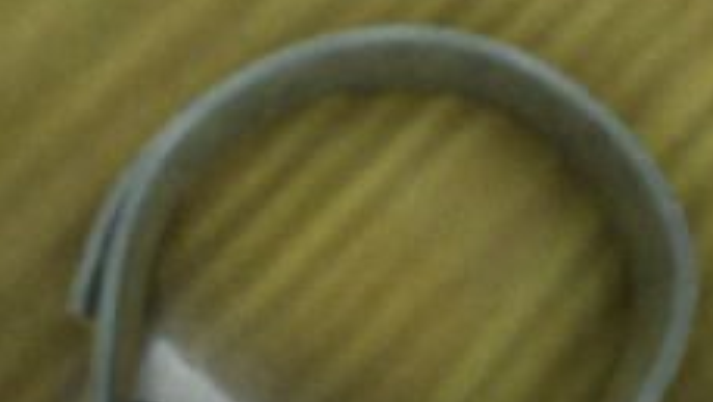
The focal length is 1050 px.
Q: Camera distance of the spot at pixel (x=440, y=257)?
A) 13.6 cm B) 19.7 cm
A: A
Q: I'm wondering how far the spot at pixel (x=481, y=185) is from the spot at pixel (x=487, y=341).
A) 3.3 cm B) 2.0 cm
A: B
Q: Is the spot at pixel (x=431, y=172) less than 9 cm away from where the picture was taken?
A) No B) Yes
A: A
Q: Camera distance of the spot at pixel (x=328, y=194)?
A) 13.7 cm B) 7.3 cm
A: A
Q: What's the z-distance of the spot at pixel (x=518, y=107) from the camera?
A) 72.0 cm B) 23.6 cm C) 13.5 cm D) 41.2 cm
A: C
Q: Please verify whether the lens is less than 10 cm from the spot at pixel (x=487, y=341).
A) Yes B) No
A: B
